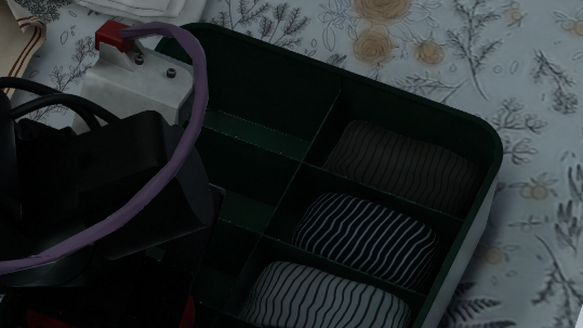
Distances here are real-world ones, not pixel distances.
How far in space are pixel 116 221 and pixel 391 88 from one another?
0.39 metres

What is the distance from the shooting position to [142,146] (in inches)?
45.81

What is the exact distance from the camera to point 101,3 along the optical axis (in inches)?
63.33

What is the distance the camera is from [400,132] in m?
1.50

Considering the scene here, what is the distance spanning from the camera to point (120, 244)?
1.19 metres

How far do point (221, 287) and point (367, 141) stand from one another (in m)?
0.13

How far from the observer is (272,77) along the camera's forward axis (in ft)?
4.96

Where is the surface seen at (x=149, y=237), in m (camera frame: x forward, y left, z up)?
(1.188, 0.073, -0.038)

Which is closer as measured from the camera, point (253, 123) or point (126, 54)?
point (126, 54)

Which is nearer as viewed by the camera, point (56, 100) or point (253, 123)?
point (56, 100)

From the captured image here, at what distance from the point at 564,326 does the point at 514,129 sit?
0.15 m

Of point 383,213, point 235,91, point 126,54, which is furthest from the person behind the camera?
point 235,91

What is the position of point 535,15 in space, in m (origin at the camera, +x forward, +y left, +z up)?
(1.603, -0.170, 0.103)

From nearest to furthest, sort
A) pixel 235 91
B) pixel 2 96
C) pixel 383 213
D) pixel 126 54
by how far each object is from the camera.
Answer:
pixel 2 96 < pixel 126 54 < pixel 383 213 < pixel 235 91

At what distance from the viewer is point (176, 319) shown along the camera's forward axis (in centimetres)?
129.9

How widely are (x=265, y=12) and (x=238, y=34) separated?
121 millimetres

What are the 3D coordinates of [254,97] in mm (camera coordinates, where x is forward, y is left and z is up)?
(1536, 25, 44)

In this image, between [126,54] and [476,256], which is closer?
[126,54]

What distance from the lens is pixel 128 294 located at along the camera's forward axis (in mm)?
1290

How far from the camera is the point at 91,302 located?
50.97 inches

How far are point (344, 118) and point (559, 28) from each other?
0.606ft

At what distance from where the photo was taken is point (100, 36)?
128.4cm

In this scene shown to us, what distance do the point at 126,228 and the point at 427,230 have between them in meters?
0.30
